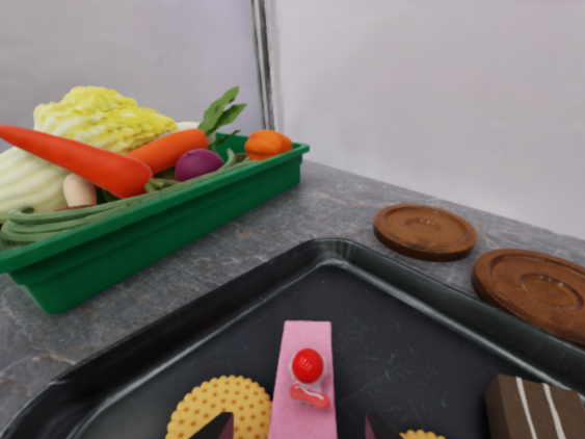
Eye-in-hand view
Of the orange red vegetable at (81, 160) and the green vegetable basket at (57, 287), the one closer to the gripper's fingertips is the green vegetable basket.
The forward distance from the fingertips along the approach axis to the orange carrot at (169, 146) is 0.23 metres.
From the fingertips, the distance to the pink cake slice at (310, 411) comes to 0.02 metres.
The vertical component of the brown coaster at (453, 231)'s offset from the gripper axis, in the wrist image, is 0.07 metres up.
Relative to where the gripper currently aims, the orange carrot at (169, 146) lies 0.18 metres to the left and 0.17 metres up.
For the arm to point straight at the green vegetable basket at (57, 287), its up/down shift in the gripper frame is 0.03 metres up.
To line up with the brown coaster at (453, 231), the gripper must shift right.
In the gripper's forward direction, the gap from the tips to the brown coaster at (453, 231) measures 0.20 metres.
